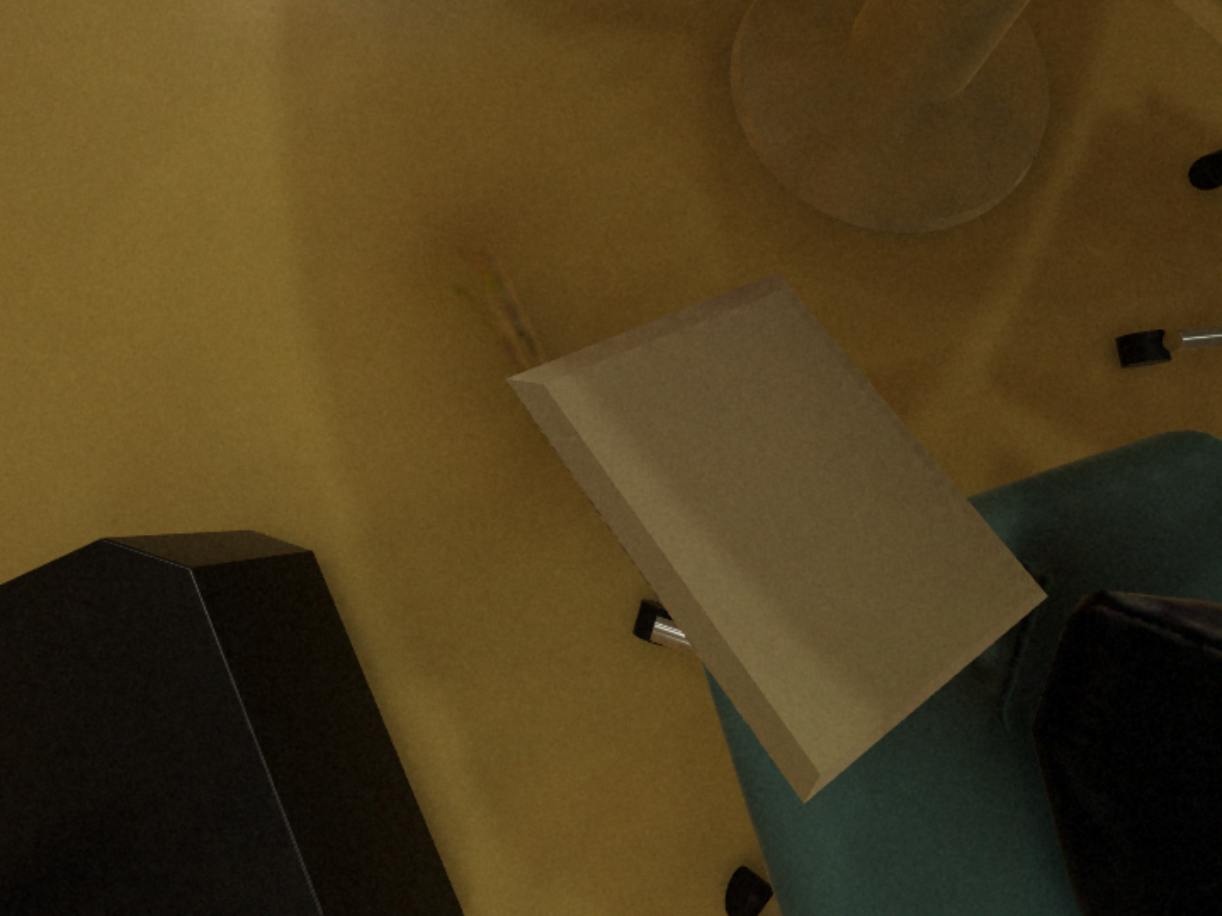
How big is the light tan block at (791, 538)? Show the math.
Real size ≈ 13.4 cm
Edge pixels: (620, 333), (926, 699)
Apparent size = √((926 − 620)² + (699 − 333)²) = 477 px
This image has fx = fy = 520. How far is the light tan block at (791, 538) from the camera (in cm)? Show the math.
Depth = focal length × real size ÷ apparent size = 520 × 13.4 ÷ 477 = 14.6 cm
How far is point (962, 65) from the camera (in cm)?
72.9
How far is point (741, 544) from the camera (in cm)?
14.8
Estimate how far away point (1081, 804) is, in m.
0.311
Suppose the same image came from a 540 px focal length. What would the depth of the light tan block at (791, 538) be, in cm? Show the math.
Depth = focal length × real size ÷ apparent size = 540 × 13.4 ÷ 477 = 15.2 cm
